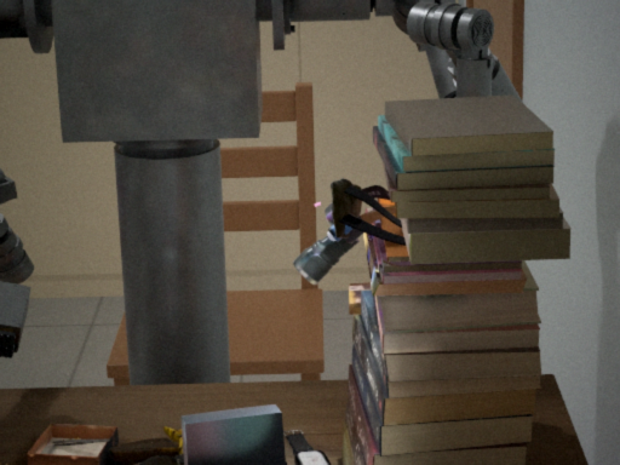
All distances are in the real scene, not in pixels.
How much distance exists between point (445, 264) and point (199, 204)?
74.0 cm

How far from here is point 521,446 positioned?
155.2cm

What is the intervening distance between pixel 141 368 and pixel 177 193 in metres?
0.29

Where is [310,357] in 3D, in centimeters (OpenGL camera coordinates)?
(0.1, -24.2, -287.0)

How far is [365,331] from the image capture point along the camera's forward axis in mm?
1704

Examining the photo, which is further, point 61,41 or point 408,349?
point 61,41

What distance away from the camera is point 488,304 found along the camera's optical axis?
151.3 cm

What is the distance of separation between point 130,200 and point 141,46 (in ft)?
0.77

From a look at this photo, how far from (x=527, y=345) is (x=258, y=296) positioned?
171.7 cm

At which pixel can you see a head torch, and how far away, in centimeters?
(315, 262), 159.1 centimeters

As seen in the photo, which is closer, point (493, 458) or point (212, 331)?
point (493, 458)

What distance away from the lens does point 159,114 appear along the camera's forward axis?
2.10 metres

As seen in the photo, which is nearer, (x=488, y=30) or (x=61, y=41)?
(x=488, y=30)

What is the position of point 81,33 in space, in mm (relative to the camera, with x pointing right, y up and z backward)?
(-317, 276, -2065)

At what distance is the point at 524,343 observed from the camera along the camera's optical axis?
59.61 inches

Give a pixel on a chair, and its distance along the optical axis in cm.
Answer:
[269, 213], 319.3 cm

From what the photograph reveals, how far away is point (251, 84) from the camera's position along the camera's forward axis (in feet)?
6.85

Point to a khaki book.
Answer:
[464,135]

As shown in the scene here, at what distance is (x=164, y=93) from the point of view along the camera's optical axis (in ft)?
6.86

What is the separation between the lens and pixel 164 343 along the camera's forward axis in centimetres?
221.7
